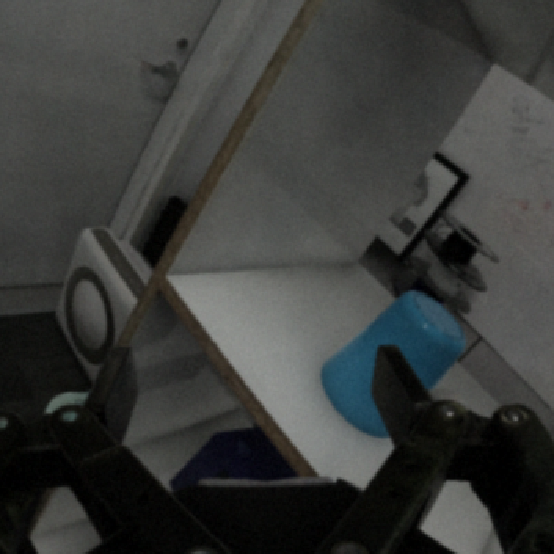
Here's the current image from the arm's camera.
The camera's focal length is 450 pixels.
Query: Looking at this photo, what's the depth of the spot at (105,142)?
Result: 138.5 cm
Query: Which of the spot at (16,477) and the spot at (444,151) is at the front, depth-wise?
Result: the spot at (16,477)
Query: How far away from the viewer does the spot at (218,311) sit?
Result: 30.7 cm
Query: Guess how far the spot at (74,57) is from the lens.
Result: 108.4 cm
